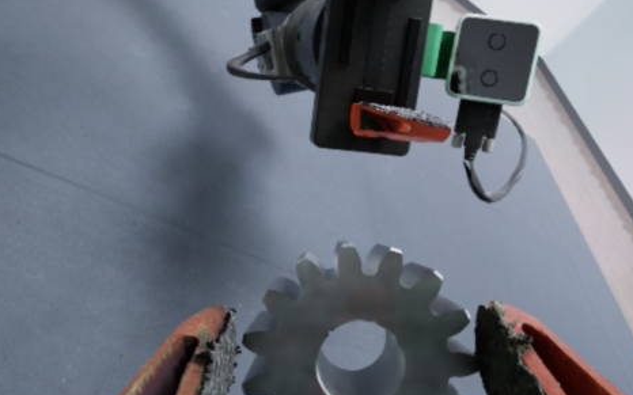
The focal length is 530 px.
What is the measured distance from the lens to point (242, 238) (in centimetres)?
38.5

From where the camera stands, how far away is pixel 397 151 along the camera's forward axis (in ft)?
0.879

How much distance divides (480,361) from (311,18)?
22.4 centimetres

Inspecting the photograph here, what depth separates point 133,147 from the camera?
37.6 cm

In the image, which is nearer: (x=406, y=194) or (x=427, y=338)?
(x=427, y=338)

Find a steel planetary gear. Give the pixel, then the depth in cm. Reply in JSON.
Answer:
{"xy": [410, 306], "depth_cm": 9.4}

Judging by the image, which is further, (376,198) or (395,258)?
(376,198)

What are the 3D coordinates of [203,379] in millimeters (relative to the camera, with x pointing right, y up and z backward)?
(-16, -26, -77)

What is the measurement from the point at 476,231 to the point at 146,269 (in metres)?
0.414

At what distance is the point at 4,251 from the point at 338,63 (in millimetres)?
198

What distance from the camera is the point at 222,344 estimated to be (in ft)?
0.276

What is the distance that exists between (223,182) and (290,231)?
0.213 feet

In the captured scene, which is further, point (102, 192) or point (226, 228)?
point (226, 228)

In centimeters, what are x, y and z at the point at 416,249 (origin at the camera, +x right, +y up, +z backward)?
(9.7, -5.0, -51.5)

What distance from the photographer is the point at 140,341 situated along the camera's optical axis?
0.952 ft

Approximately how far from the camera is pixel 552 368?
0.082 m

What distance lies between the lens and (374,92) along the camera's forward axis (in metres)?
0.256

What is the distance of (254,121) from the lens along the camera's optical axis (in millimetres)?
486
